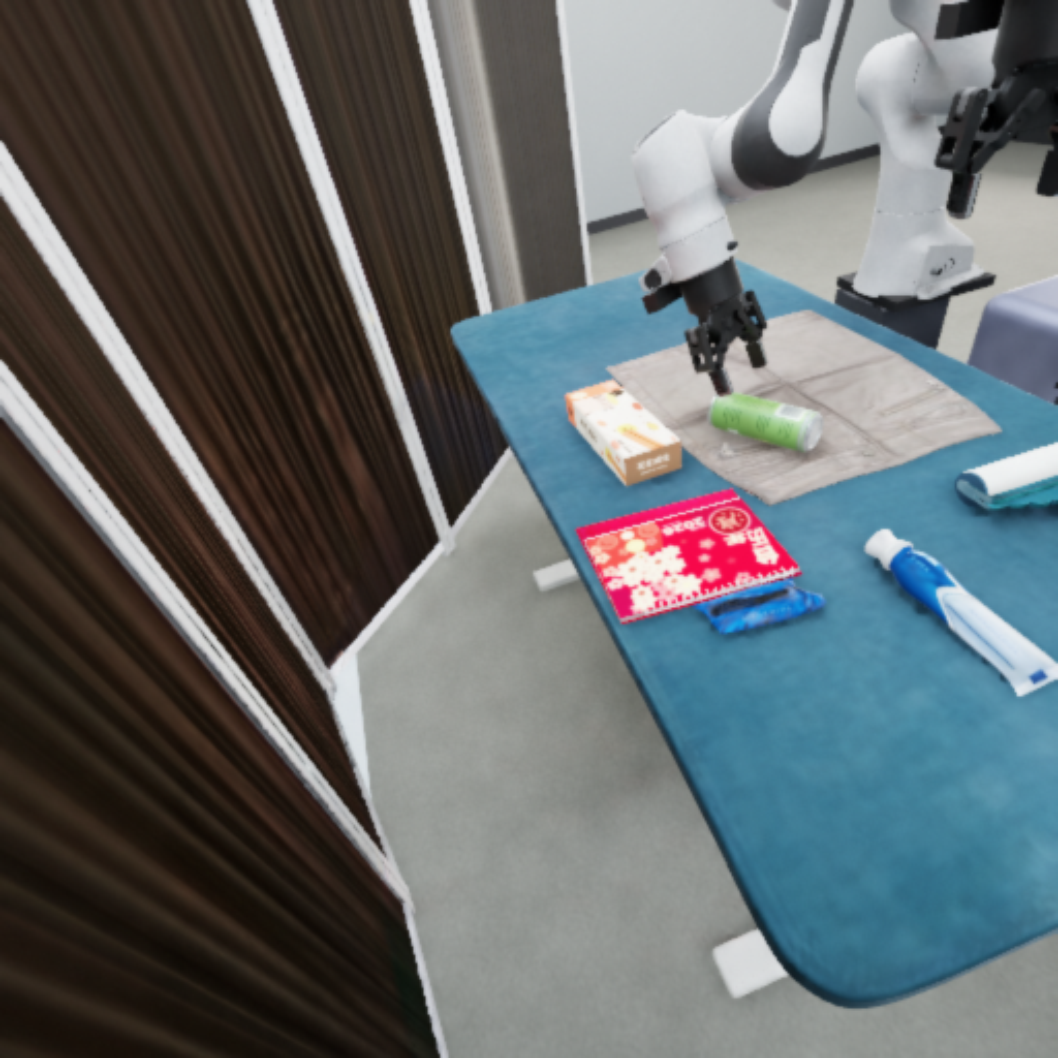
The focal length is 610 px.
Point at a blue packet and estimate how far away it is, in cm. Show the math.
Pixel: (734, 612)
Edges: (708, 619), (809, 592)
Apparent size = sqrt((809 - 708)^2 + (619 - 592)^2) = 105 px
Real size: about 11.0 cm
Depth = focal length * real size / apparent size = 610 * 11.0 / 105 = 63.9 cm
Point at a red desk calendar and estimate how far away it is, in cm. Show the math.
Pixel: (658, 546)
Edges: (599, 576), (768, 530)
Apparent size = sqrt((768 - 599)^2 + (576 - 530)^2) = 175 px
Real size: about 21.1 cm
Depth = focal length * real size / apparent size = 610 * 21.1 / 175 = 73.5 cm
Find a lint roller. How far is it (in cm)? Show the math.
Pixel: (974, 488)
Edges: (1004, 458), (1018, 508)
Apparent size = sqrt((1018 - 1004)^2 + (508 - 458)^2) = 52 px
Real size: about 6.2 cm
Depth = focal length * real size / apparent size = 610 * 6.2 / 52 = 72.7 cm
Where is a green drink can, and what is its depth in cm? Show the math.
Pixel: (744, 422)
Edges: (709, 406), (819, 434)
Apparent size = sqrt((819 - 709)^2 + (434 - 406)^2) = 114 px
Real size: about 15.4 cm
Depth = focal length * real size / apparent size = 610 * 15.4 / 114 = 82.4 cm
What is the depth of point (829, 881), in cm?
45.6
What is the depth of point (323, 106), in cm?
126.3
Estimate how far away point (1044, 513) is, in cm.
69.3
